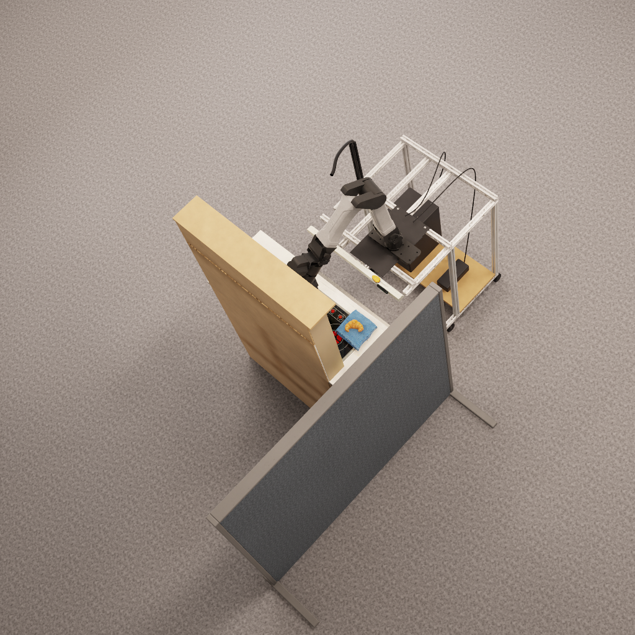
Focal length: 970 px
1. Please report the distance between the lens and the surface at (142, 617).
Estimated at 3.69 metres.
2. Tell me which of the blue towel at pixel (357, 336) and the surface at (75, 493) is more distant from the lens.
It would be the surface at (75, 493).
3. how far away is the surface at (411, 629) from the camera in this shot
I'd say 3.51 metres.
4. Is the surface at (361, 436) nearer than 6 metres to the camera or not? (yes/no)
Yes.
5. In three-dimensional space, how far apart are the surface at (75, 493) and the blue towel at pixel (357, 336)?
1.45 metres or so.
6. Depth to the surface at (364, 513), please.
The camera is 3.73 metres from the surface at (364, 513).
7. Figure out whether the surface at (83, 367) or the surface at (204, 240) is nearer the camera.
The closer one is the surface at (204, 240).
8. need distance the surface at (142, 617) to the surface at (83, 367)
It comes to 1.13 metres.
